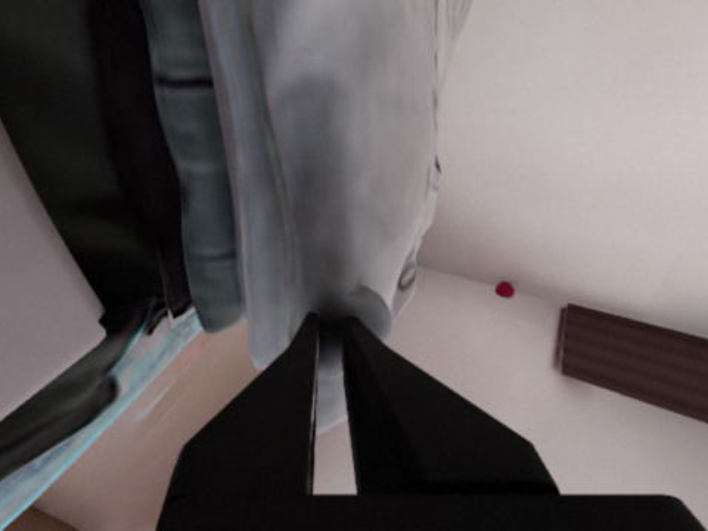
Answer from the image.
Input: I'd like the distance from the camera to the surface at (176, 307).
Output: 226 mm
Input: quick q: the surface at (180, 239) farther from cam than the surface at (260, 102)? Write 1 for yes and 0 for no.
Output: 1
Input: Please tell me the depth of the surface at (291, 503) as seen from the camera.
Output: 44 mm
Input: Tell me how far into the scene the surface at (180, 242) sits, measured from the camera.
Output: 201 mm
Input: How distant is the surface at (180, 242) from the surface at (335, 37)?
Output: 161 mm
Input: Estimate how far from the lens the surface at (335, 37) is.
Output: 84 mm
